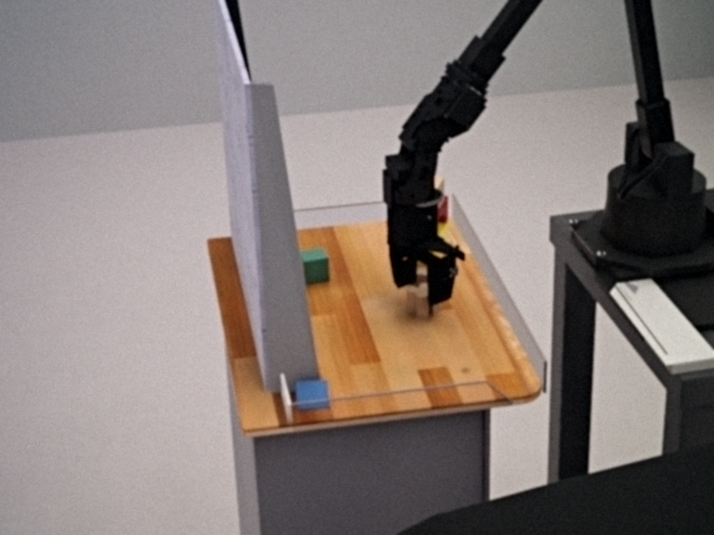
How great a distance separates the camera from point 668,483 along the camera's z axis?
110.2cm

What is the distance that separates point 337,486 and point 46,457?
1.269m

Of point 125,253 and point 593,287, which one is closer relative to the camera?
point 593,287

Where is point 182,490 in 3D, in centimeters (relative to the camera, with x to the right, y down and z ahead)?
(-28.7, 36.9, 249.5)

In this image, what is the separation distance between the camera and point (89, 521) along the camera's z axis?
2428 mm

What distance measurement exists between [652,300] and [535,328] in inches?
56.55

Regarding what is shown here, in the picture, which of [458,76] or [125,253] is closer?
[458,76]

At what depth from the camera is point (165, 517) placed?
2431 millimetres

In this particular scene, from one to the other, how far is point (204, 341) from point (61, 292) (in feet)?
1.263

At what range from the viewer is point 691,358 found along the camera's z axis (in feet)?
4.609

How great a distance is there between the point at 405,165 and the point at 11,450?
1.378 metres

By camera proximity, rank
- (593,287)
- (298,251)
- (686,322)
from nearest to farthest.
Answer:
1. (298,251)
2. (686,322)
3. (593,287)

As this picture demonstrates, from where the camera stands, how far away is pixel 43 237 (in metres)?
3.371

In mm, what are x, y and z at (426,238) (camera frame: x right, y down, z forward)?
(69, -29, 1510)

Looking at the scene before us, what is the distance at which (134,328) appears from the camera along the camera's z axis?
9.805ft

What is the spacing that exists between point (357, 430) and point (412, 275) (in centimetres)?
22.0

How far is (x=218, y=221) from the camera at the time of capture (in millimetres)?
3416

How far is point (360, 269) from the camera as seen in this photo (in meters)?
1.656

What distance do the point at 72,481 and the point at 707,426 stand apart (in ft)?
4.520

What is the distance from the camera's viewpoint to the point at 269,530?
1450 millimetres

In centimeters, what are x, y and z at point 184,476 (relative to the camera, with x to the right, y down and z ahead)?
(-28.9, 34.9, 253.3)

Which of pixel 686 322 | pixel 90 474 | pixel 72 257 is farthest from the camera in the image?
pixel 72 257

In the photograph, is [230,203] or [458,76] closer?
[458,76]
